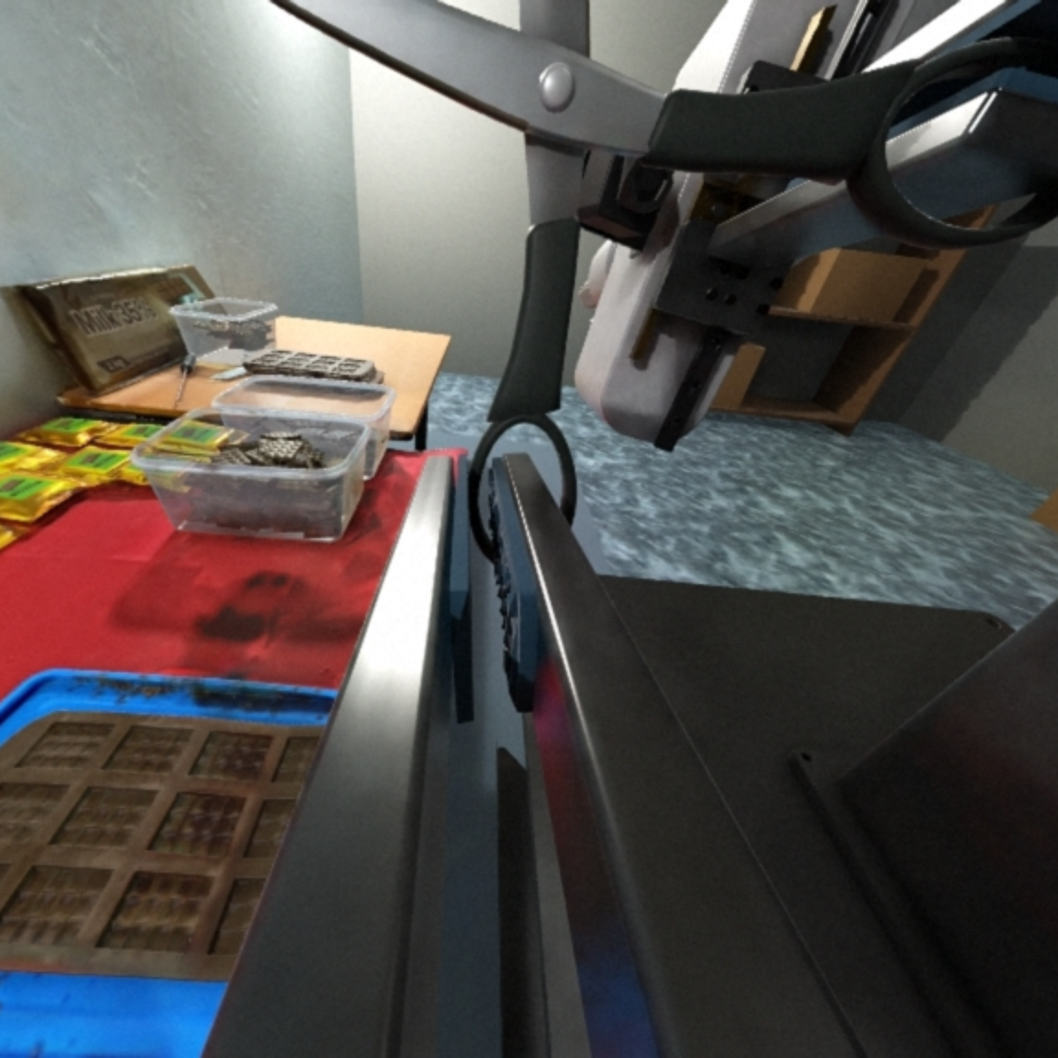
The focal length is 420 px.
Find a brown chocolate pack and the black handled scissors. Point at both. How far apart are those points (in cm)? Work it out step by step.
Brown chocolate pack: at (85, 324), depth ≈ 60.1 cm
Black handled scissors: at (603, 101), depth ≈ 6.3 cm
Offset in the image plane ≈ 61.6 cm
Depth offset = 60.1 - 6.3 = 53.8 cm
Distance = √(offset in the image plane² + depth offset²) = √(61.6² + 53.8²) = 81.8 cm
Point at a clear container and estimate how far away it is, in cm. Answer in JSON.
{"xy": [331, 395], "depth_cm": 58.3}
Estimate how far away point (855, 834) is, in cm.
26.8
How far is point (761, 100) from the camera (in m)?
0.06
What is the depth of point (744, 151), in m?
0.06
